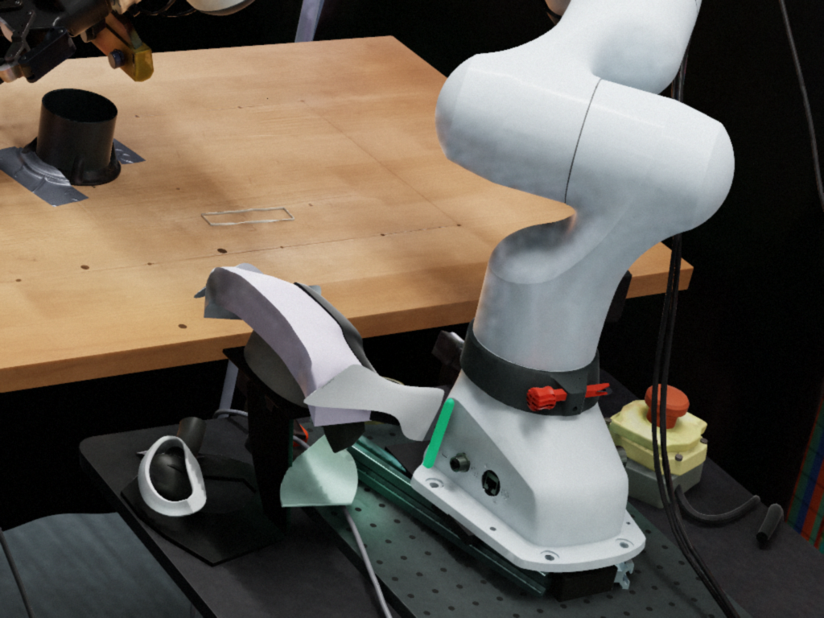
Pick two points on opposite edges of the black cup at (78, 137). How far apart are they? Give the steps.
Physical span: about 12.8 cm
Opposite edges: (15, 180), (117, 112)
Span in pixels = sqrt((117 - 15)^2 + (180 - 112)^2) = 123 px
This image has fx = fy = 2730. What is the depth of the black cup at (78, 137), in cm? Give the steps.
Depth = focal length * physical span / span in pixels = 2730 * 12.8 / 123 = 284.1 cm
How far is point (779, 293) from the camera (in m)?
3.12
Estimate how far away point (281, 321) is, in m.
2.24
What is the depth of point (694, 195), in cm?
224.9
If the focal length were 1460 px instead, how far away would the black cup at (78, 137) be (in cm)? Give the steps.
Depth = focal length * physical span / span in pixels = 1460 * 12.8 / 123 = 151.9 cm
